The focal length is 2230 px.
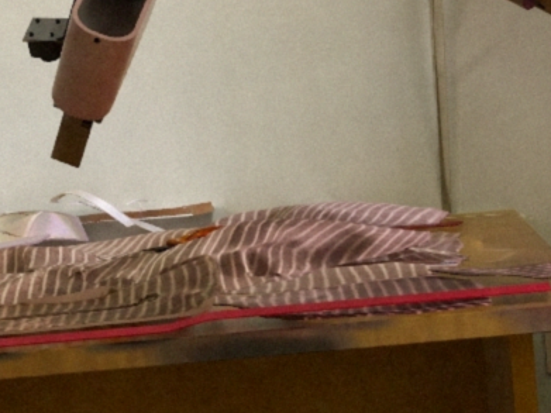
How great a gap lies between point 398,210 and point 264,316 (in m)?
0.207

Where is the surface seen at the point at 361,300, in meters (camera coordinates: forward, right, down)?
(1.490, 0.057, 0.063)

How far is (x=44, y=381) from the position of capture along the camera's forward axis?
1.882 meters

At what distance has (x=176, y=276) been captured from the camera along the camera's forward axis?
1586 mm

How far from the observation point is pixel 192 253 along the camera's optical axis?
1.616 meters

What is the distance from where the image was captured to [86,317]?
1544 mm

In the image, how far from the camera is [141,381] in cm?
188.1

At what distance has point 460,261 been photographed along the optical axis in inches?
62.89

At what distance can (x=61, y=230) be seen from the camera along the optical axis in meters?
1.819

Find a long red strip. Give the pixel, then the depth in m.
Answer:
(402, 298), 1.487 m

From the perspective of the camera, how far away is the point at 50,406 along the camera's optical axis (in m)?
1.885

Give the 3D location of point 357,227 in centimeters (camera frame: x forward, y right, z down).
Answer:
(160.2, 5.8, 1.5)
